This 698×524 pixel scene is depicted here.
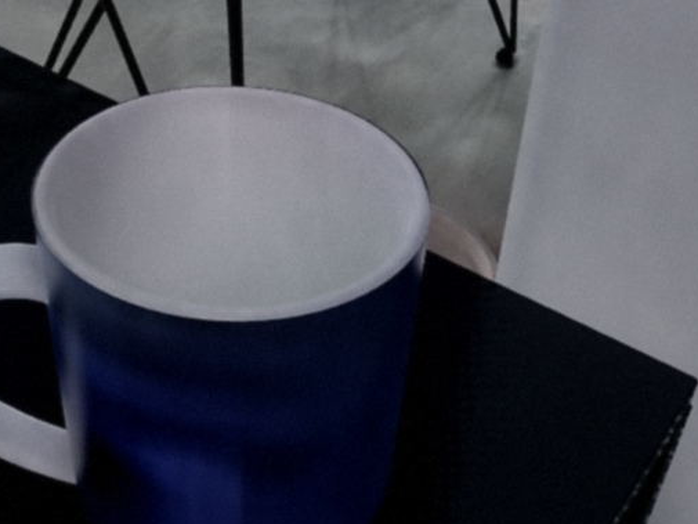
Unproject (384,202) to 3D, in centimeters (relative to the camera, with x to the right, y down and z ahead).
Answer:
(0.8, -1.3, 25.6)

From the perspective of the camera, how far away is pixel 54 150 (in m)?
0.236

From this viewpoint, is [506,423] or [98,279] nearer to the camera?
[98,279]

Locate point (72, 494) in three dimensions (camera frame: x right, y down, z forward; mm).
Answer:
(-69, 58, 291)

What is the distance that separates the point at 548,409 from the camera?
32.1cm

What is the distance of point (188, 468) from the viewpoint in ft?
0.764

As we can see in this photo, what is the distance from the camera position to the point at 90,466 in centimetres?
25.1

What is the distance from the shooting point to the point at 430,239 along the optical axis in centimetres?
136.9

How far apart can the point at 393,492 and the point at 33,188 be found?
0.406 ft

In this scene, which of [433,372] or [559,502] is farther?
[433,372]

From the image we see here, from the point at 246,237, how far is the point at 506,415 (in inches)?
3.52

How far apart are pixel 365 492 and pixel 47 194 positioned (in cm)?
9.7

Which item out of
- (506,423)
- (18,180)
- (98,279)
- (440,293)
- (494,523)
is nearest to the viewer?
(98,279)

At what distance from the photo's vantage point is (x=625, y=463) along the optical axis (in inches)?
12.16

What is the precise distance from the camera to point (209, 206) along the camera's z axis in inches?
10.93

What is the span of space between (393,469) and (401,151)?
95mm

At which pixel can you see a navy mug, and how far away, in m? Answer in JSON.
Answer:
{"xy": [277, 228], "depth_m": 0.283}

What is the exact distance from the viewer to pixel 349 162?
0.261 m
